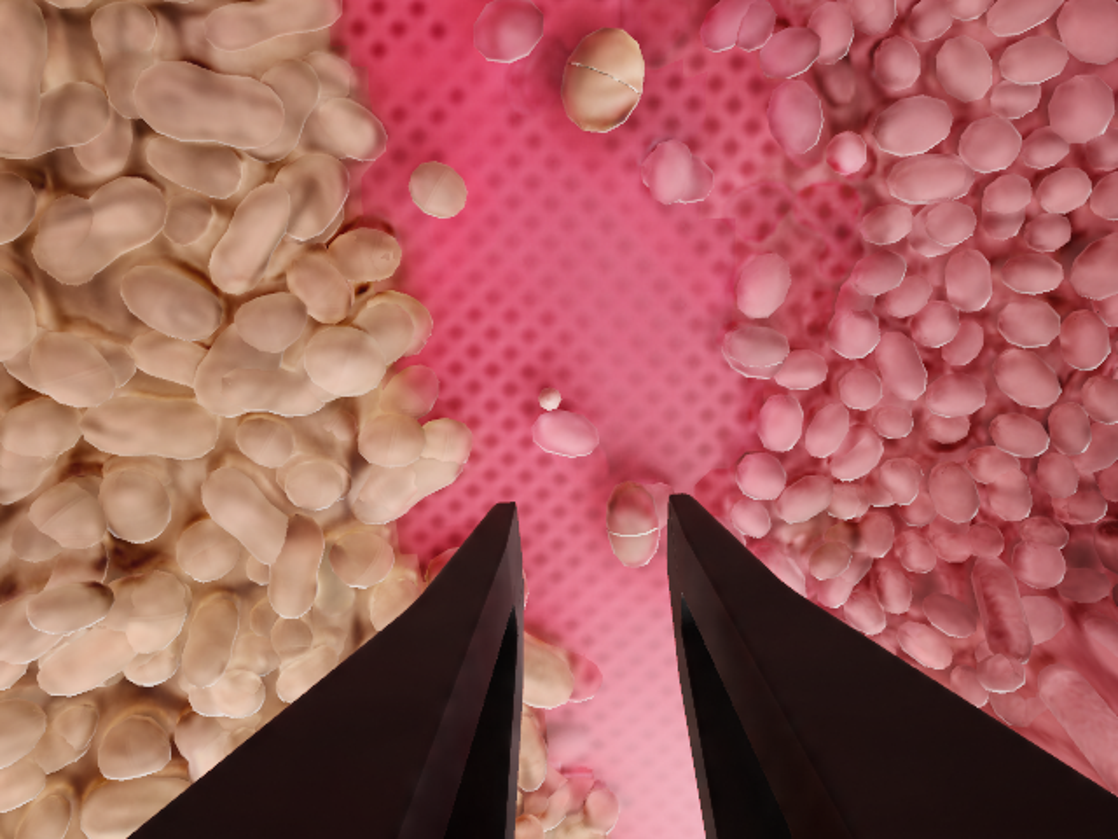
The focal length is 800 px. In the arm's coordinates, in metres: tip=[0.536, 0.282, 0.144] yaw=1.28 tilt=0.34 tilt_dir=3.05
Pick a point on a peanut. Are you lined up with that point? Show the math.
Peanut: pixel (631, 497)
Where the gripper would land: (606, 414)
Error right in the image ≈ 0.006 m
Error up in the image ≈ -0.016 m
Image right, in the arm's axes = (cos(yaw), sin(yaw)) = (cos(1.28), sin(1.28)) = (0.287, 0.958)
Image up, in the arm's axes = (-sin(yaw), cos(yaw)) = (-0.958, 0.287)
Move = error right * image right + error up * image up = 0.006 * (0.287, 0.958) + (-0.016) * (-0.958, 0.287) = (0.017, 0.001) m
Goal = tip + move = (0.536, 0.282) + (0.017, 0.001) = (0.553, 0.283) m
Distance to move = sqrt(0.017^2 + 0.001^2) = 0.017 m
Lined up (within 0.02 m)? 0.017 < 0.02, so yes
